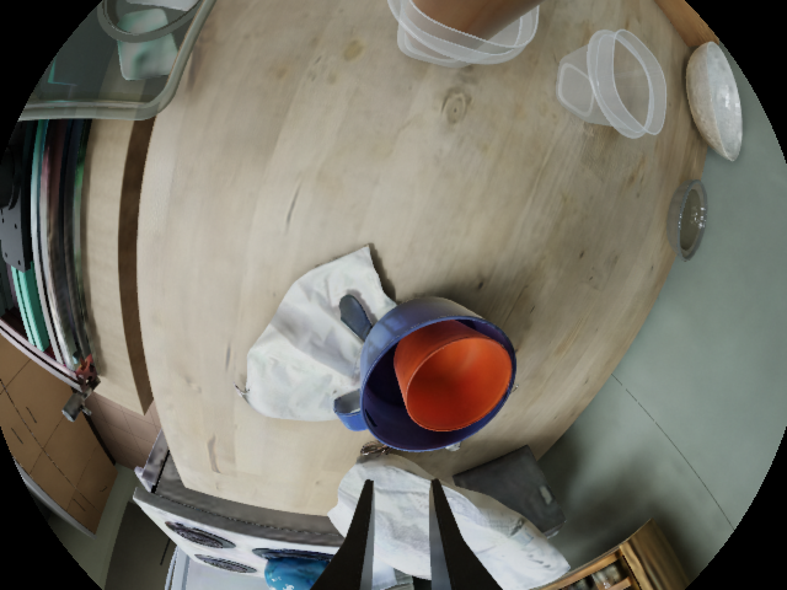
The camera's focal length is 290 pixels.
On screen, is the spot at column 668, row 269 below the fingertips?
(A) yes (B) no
B
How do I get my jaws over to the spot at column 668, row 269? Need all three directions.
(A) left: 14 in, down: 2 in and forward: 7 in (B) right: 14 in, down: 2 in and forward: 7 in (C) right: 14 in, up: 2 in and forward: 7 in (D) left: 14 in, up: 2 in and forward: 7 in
C
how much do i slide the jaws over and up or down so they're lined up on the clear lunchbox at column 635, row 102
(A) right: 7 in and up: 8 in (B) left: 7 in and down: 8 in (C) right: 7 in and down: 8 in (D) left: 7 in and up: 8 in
A
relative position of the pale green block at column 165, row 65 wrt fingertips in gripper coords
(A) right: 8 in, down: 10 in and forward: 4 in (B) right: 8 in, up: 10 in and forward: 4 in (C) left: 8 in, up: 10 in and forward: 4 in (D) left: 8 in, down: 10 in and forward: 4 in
C
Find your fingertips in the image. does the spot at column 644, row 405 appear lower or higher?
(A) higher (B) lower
A
